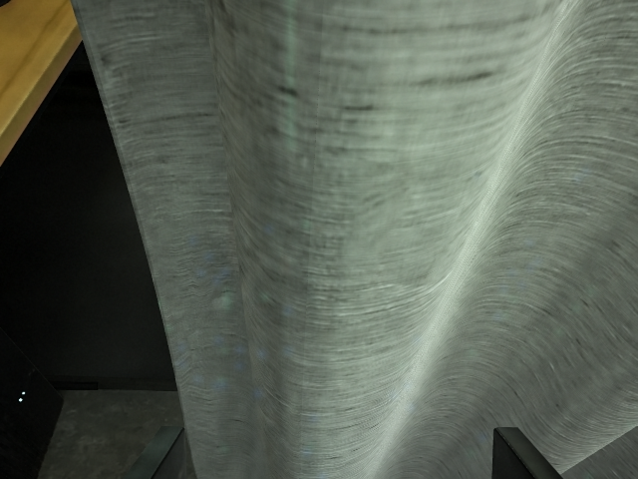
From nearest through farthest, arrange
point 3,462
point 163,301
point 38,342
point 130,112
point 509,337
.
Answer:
point 130,112, point 163,301, point 509,337, point 3,462, point 38,342

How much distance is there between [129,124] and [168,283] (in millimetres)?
115

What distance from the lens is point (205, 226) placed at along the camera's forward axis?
266 millimetres

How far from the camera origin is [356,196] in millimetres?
113

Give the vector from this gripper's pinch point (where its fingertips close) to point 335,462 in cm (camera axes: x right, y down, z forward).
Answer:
(0.4, 6.5, 13.0)

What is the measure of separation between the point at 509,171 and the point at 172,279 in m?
0.193

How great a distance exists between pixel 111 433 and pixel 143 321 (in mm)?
354

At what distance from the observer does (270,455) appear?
1.029 ft

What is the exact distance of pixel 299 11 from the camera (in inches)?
3.24

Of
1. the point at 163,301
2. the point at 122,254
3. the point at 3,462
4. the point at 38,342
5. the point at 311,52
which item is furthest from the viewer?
the point at 122,254

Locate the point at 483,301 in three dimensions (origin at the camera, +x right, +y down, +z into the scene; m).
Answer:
(0.108, 0.041, 0.326)

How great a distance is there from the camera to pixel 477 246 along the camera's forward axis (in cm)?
24.0

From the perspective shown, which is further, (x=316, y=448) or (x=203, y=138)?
(x=316, y=448)

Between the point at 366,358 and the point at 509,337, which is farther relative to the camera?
the point at 509,337

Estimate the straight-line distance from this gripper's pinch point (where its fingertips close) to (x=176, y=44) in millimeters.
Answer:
151

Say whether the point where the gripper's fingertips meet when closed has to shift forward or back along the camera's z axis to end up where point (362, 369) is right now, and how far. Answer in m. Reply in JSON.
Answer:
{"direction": "forward", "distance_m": 0.037}

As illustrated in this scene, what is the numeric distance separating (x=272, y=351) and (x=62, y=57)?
1295mm

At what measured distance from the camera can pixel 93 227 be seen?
185.3 cm

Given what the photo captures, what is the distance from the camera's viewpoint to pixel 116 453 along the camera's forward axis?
1.340 meters

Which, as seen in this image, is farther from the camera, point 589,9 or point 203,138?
point 203,138

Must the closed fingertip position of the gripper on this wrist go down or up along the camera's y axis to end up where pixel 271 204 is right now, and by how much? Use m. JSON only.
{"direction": "up", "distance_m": 0.070}

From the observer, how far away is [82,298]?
5.414 feet

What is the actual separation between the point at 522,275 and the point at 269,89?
25.1cm

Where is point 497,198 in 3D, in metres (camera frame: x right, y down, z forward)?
(0.078, -0.018, 0.217)

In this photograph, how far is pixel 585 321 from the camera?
29.5 cm

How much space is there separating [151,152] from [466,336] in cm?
25.5

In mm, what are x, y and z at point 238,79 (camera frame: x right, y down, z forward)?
(-17, -33, 103)
